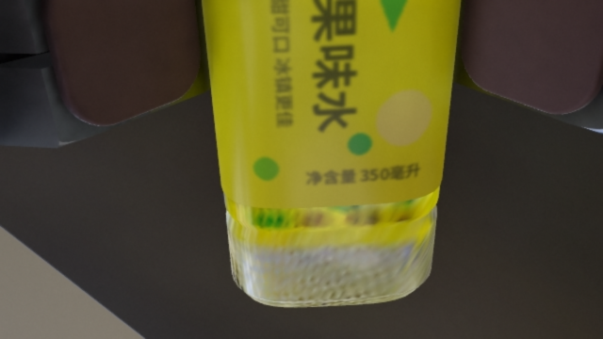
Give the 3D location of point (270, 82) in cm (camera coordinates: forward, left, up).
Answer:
(11.8, 0.6, 1.8)

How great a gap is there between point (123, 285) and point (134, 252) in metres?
0.02

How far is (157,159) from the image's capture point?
8.46 inches

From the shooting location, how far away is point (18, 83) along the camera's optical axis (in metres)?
0.10

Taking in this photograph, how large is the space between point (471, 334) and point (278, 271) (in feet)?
0.49

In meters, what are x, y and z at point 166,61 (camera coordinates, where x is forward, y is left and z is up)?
(0.115, 0.027, 0.022)

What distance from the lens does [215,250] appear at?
235 mm

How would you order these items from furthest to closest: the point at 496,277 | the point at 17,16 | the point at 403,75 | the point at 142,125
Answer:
the point at 496,277
the point at 142,125
the point at 403,75
the point at 17,16

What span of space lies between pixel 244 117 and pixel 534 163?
136 millimetres

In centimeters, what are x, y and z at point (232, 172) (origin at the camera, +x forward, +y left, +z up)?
(13.2, 1.6, -0.1)

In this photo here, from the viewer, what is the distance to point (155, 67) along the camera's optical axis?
113mm

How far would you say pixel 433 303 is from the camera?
247mm

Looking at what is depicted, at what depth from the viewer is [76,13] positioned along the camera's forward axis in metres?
0.10

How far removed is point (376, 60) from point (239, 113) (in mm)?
31

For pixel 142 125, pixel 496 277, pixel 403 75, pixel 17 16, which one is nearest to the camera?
pixel 17 16

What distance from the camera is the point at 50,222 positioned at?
0.751 ft

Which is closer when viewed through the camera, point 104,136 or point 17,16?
point 17,16

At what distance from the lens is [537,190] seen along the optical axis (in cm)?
22.0

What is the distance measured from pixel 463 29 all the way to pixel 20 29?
85mm

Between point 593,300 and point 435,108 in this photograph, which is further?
point 593,300

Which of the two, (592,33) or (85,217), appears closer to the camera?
(592,33)

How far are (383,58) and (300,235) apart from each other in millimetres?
47

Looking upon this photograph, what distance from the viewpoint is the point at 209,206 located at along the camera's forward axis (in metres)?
0.23
